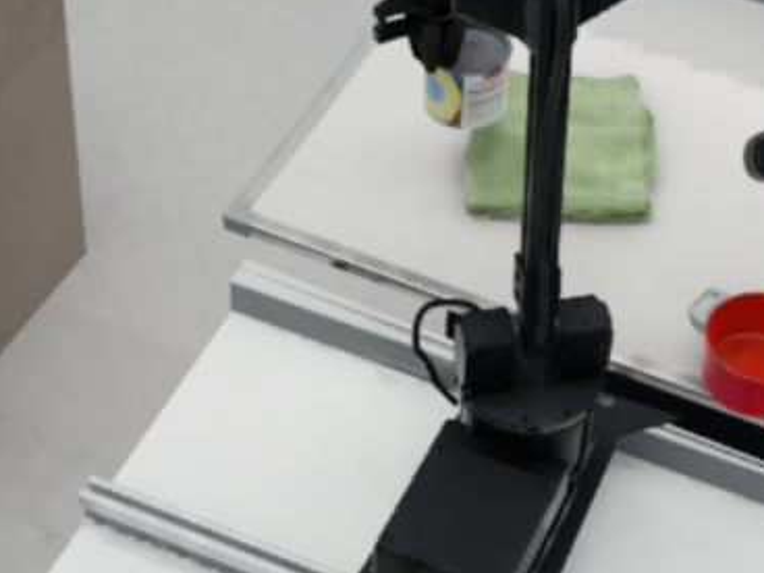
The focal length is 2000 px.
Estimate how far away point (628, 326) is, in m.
1.486
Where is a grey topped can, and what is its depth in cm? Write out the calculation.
Pixel: (455, 96)
Opposite edges: (423, 102), (506, 93)
Span in the image = √((506 - 423)² + (102 - 93)²) = 83 px
Actual span ≈ 6.4 cm
Distance = focal length × actual span / span in the image = 2000 × 6.4 / 83 = 154.2 cm
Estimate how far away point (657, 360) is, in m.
1.465
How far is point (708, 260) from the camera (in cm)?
153.5
